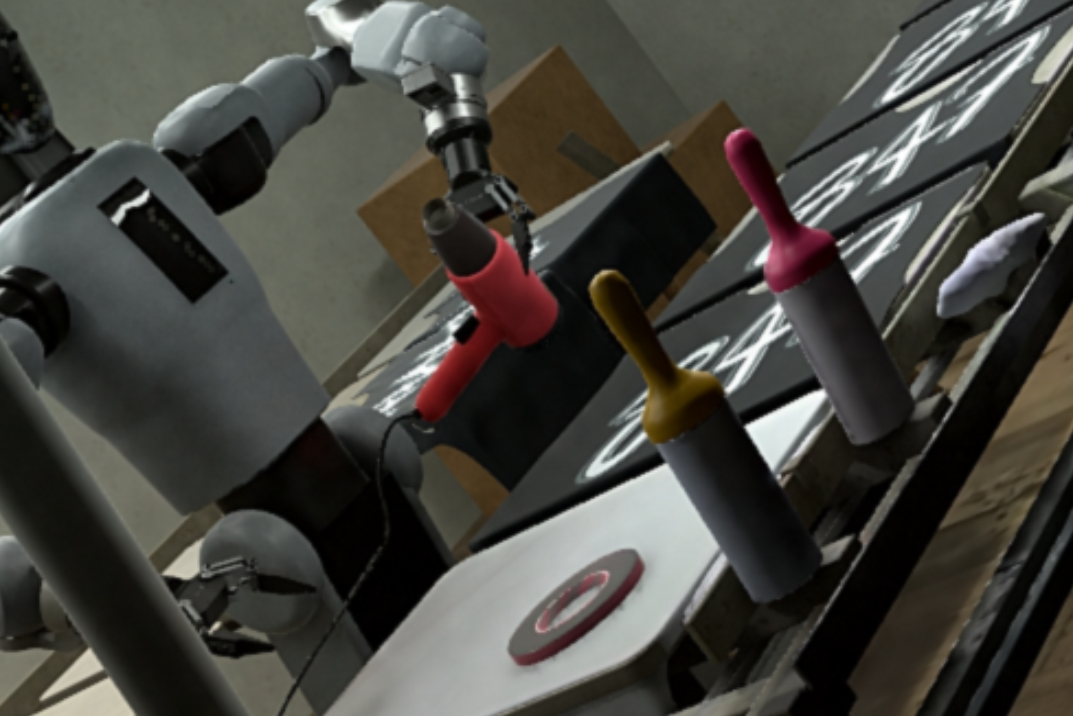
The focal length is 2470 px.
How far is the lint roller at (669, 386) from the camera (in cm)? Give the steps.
Actual span: about 28.8 cm
Endpoints: (597, 274), (798, 587)
Span in the image = sqrt((798 - 597)^2 + (587 - 274)^2) = 372 px
Depth = focal length * actual span / span in the image = 2470 * 28.8 / 372 = 191.2 cm
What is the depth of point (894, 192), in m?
2.735
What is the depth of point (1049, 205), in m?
2.432
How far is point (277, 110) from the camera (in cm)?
288.1
